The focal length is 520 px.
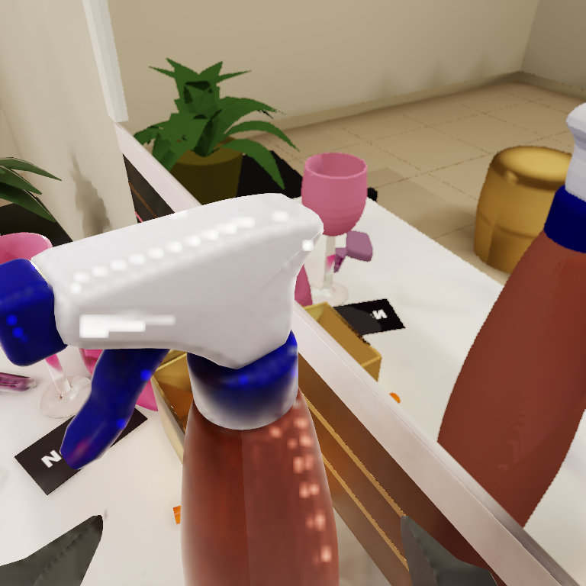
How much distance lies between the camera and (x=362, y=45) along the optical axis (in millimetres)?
179

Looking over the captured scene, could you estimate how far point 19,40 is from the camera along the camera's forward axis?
1.046 m

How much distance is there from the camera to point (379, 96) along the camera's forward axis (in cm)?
18.1

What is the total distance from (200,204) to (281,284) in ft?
0.899

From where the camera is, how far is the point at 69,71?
696 mm

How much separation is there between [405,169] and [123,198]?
559 millimetres

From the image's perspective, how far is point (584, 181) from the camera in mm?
128

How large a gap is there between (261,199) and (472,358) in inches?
4.06

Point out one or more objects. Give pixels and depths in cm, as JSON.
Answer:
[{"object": "plant", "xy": [18, 194], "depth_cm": 69.9}, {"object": "purple hair clip", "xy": [17, 384], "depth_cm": 42.5}, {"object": "reddish-brown spray bottle", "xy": [104, 297], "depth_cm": 9.3}]

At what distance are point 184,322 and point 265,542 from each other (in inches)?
3.49

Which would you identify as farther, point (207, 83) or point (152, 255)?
point (207, 83)

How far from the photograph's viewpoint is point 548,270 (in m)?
0.145

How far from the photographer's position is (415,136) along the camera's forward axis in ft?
0.564

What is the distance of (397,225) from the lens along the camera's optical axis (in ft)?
0.641

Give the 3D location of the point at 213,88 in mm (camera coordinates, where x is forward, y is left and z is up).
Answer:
(297, 46, 118)

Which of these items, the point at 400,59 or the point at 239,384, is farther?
the point at 400,59

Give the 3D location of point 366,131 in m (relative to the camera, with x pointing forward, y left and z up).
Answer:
(0.193, -0.027, 0.060)

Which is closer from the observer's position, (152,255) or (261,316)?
(152,255)
